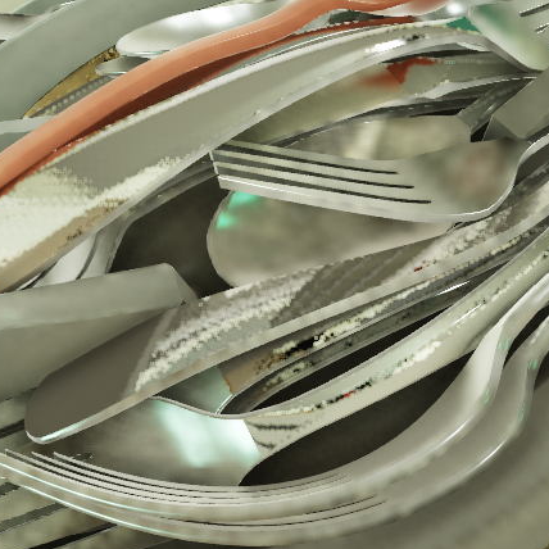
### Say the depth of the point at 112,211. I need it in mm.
63 mm

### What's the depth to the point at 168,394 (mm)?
71 mm

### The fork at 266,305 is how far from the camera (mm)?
62 mm

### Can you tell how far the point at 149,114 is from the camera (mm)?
66 mm

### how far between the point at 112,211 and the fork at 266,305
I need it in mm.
31 mm

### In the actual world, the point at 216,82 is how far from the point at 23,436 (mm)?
79 mm

